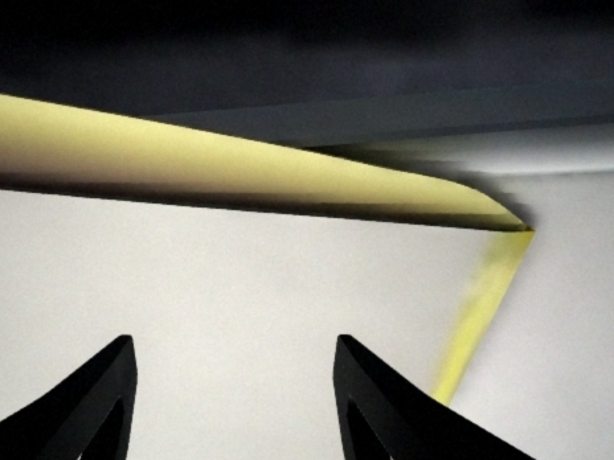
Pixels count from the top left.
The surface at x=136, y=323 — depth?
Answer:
17.6 cm, roughly.
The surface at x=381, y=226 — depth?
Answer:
17.2 cm, roughly.
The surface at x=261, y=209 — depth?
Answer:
16.5 cm, roughly.
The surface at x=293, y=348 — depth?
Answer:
19.3 cm, roughly.
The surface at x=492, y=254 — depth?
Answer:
18.5 cm, roughly.
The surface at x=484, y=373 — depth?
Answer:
22.5 cm, roughly.
